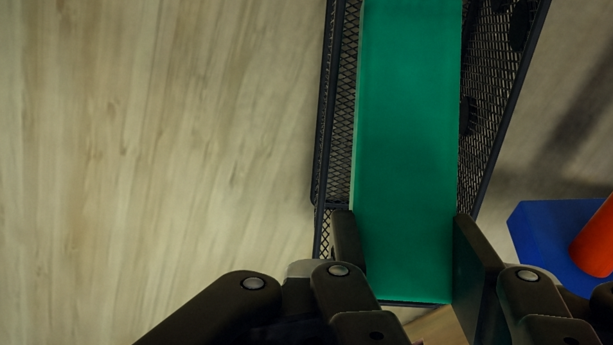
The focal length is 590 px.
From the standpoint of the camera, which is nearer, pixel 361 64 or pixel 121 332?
pixel 361 64

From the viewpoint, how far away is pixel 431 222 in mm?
164

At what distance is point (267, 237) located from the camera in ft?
1.03

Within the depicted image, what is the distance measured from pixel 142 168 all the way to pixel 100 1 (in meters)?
0.09

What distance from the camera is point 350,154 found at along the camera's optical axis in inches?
10.72

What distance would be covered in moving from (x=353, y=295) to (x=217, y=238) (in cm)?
20.7

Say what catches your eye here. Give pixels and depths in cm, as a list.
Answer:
- green block [416, 141]: 16.8 cm
- black mesh container [526, 38]: 17.4 cm

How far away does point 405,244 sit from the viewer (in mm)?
163

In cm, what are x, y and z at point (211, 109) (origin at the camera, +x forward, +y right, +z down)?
(26.2, -4.2, -2.8)

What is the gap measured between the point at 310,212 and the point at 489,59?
0.424 feet

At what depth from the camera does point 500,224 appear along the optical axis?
0.997 feet

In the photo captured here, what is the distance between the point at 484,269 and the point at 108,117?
7.48 inches

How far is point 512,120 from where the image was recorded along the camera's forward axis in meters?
0.26

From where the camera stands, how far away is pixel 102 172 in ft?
0.94

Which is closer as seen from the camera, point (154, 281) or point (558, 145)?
point (558, 145)

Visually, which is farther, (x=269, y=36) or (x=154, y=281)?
(x=154, y=281)

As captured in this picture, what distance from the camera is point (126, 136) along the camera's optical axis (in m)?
0.27

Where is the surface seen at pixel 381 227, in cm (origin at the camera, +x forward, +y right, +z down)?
(16.4, 2.1, 1.5)
